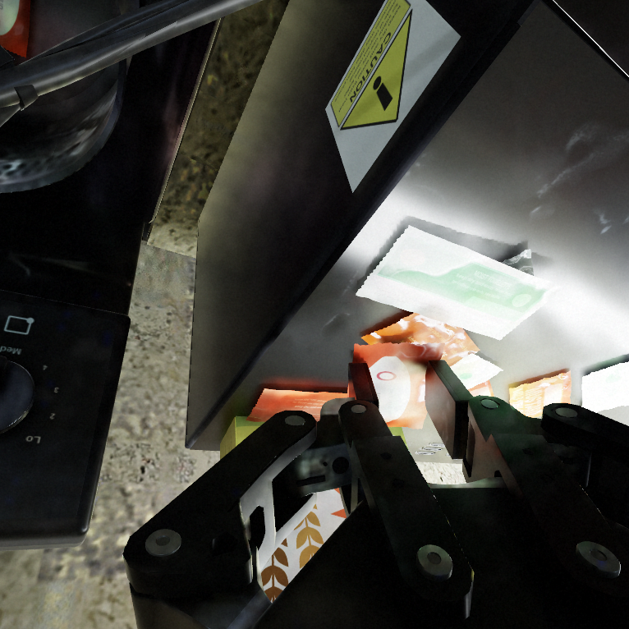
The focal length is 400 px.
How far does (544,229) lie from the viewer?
0.555ft

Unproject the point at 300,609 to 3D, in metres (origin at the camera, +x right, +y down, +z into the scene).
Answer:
(-0.002, 0.046, 0.063)

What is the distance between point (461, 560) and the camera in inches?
2.47

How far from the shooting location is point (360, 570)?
0.226 ft

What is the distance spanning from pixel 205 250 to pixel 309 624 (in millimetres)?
360

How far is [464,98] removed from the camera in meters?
0.121

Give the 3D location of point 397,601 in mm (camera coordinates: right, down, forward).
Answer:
(13, 45, 63)

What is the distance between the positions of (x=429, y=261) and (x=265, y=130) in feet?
0.611

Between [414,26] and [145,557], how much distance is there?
17.6 centimetres

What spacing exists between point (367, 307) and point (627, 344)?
19.4 cm

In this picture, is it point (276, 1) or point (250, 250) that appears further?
point (276, 1)

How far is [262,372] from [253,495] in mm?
141

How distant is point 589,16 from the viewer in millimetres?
108

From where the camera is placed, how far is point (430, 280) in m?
0.177

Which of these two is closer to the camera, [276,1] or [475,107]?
[475,107]

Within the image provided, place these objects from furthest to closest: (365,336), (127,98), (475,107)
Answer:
(127,98)
(365,336)
(475,107)

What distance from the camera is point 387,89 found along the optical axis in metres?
0.151

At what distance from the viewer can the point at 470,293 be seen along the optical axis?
0.185 metres

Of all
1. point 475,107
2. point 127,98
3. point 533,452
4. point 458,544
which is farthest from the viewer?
point 127,98

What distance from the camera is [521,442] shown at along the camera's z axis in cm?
9.3

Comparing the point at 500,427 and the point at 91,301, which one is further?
the point at 91,301

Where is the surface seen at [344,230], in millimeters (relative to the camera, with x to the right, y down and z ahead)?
(12, -33, 159)

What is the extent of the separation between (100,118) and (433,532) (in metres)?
0.303
